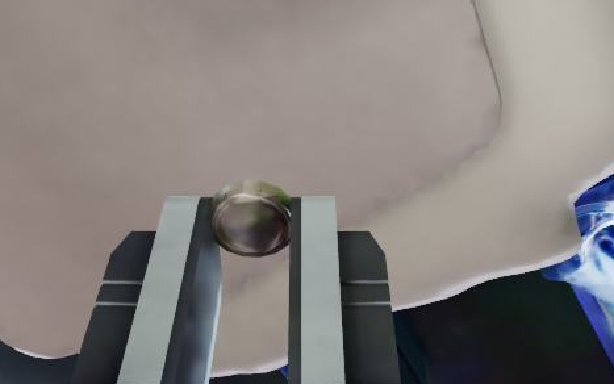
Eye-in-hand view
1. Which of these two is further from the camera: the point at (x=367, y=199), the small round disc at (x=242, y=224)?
Between the point at (x=367, y=199) and the small round disc at (x=242, y=224), the one lying at greater depth is the point at (x=367, y=199).
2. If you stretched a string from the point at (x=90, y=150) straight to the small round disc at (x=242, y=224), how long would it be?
Going straight from the point at (x=90, y=150) to the small round disc at (x=242, y=224) covers 0.268 m.
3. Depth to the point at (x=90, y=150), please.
The z-distance from the camera to the point at (x=90, y=150) is 0.372 m.
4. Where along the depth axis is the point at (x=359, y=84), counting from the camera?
From where the picture was taken, the point at (x=359, y=84) is about 0.348 m away.
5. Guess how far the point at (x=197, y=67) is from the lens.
The point at (x=197, y=67) sits 0.342 m from the camera.
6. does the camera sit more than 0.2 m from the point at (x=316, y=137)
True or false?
True
